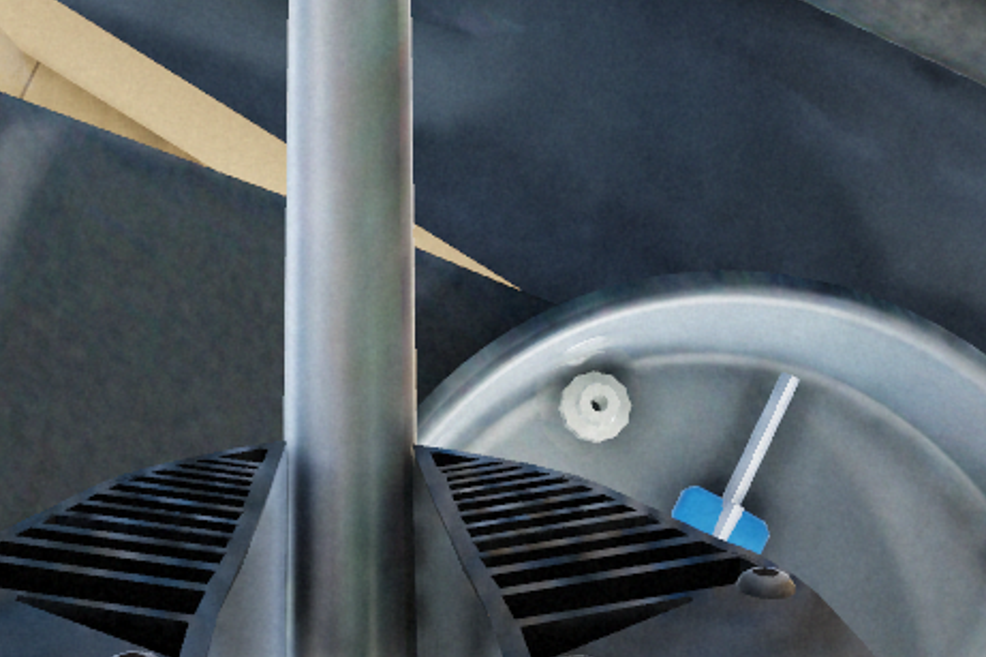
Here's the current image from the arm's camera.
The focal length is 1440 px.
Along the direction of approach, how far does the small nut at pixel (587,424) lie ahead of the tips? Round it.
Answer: 0.16 metres.
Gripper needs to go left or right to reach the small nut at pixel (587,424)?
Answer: Right.
